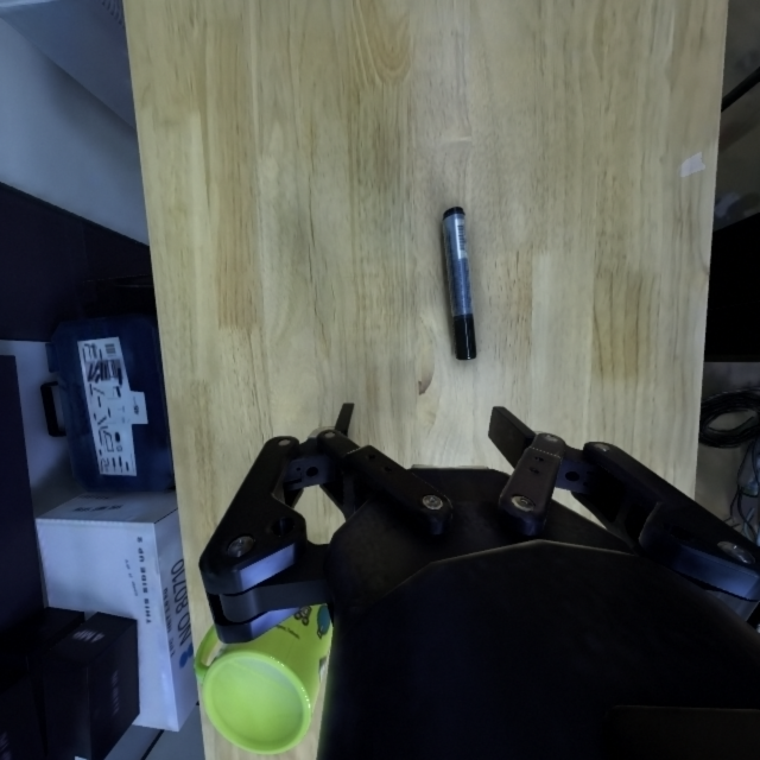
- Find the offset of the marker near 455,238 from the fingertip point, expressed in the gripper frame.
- Along the gripper's own axes, the marker near 455,238 is offset from the fingertips by 3.6 cm to the right, 12.1 cm up and 7.8 cm forward.
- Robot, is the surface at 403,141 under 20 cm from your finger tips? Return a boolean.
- False
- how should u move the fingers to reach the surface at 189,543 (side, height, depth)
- The gripper-frame move from the fingertips to the surface at 189,543 is 24.4 cm to the left, 19.3 cm down and 6.2 cm forward.
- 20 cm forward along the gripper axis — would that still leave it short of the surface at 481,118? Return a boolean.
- False
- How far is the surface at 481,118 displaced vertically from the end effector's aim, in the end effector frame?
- In the gripper frame, the vertical correction needed to align with the surface at 481,118 is 22.1 cm up.
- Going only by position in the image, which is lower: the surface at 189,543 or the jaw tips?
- The surface at 189,543 is lower in the image.
